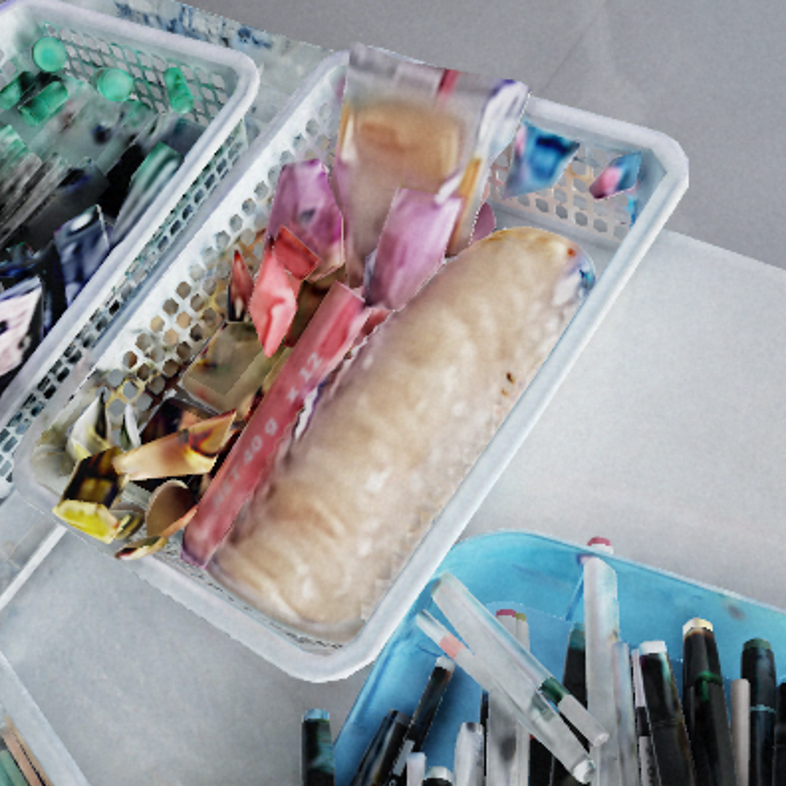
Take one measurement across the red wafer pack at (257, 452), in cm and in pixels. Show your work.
Actual size ≈ 17.6 cm
Edges: (189, 563), (355, 293)
Size in pixels = √((355 - 189)² + (563 - 293)²) = 317 px
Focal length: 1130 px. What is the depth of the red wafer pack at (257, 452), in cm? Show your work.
Distance from the camera = focal length · actual size / size in pixels = 1130 · 17.6 / 317 = 62.7 cm
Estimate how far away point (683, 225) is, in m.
1.179
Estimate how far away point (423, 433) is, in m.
0.573
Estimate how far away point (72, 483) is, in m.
0.580
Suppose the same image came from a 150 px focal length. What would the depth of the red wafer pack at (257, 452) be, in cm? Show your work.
Distance from the camera = focal length · actual size / size in pixels = 150 · 17.6 / 317 = 8.3 cm
